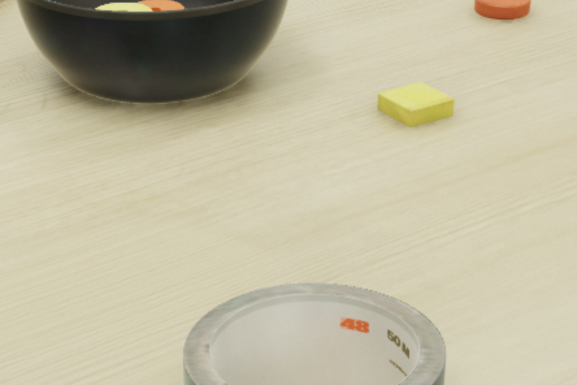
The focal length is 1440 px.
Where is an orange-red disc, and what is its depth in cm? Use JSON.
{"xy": [499, 0], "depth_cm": 96.1}
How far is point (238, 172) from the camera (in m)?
0.761
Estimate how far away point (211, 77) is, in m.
0.828
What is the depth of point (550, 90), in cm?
85.0
